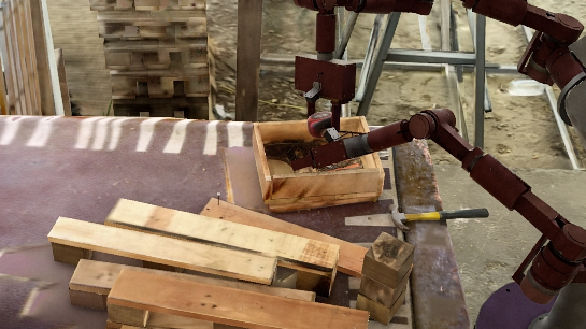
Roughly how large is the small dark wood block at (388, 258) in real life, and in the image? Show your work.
Physical size ≈ 10.8 cm
Opposite edges: (377, 281), (398, 238)
Size in pixels = √((398 − 377)² + (281 − 238)²) = 48 px
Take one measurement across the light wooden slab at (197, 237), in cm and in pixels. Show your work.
Physical size ≈ 57.2 cm
Opposite edges: (107, 215), (336, 272)
Size in pixels = √((336 − 107)² + (272 − 215)²) = 236 px
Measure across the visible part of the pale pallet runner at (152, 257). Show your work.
Physical size ≈ 54.8 cm
Opposite edges: (47, 237), (276, 281)
Size in pixels = √((276 − 47)² + (281 − 237)²) = 233 px
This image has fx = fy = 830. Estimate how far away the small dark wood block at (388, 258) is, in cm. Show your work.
Distance = focal length × physical size / size in pixels = 830 × 10.8 / 48 = 186.8 cm
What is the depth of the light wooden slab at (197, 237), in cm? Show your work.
Distance = focal length × physical size / size in pixels = 830 × 57.2 / 236 = 201.2 cm
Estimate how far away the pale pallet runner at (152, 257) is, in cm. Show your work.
Distance = focal length × physical size / size in pixels = 830 × 54.8 / 233 = 195.2 cm
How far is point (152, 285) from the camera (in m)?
1.758
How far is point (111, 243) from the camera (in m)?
1.928
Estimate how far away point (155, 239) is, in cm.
194.7
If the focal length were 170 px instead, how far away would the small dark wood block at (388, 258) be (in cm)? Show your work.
Distance = focal length × physical size / size in pixels = 170 × 10.8 / 48 = 38.3 cm
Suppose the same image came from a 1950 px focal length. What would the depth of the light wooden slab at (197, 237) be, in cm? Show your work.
Distance = focal length × physical size / size in pixels = 1950 × 57.2 / 236 = 472.6 cm
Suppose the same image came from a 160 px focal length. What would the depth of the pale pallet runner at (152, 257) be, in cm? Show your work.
Distance = focal length × physical size / size in pixels = 160 × 54.8 / 233 = 37.6 cm
